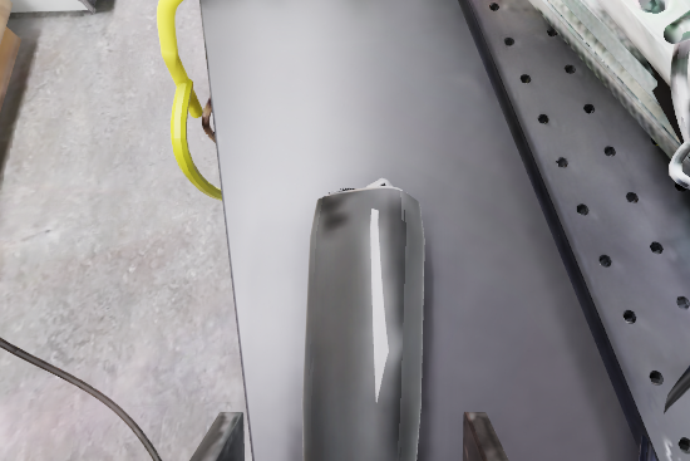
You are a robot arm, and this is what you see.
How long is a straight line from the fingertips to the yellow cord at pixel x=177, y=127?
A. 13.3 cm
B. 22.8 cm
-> B
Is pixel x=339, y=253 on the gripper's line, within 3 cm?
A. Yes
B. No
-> B
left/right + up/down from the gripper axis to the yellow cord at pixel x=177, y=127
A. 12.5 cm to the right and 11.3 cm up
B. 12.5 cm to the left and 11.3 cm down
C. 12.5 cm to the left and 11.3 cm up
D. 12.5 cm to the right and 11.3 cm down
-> C
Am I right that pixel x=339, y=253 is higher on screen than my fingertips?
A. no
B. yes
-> B
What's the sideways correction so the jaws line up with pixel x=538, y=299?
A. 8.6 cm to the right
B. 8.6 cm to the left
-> A
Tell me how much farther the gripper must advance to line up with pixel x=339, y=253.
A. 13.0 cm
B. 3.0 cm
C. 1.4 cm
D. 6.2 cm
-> B
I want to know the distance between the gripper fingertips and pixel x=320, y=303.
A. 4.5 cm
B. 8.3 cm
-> A
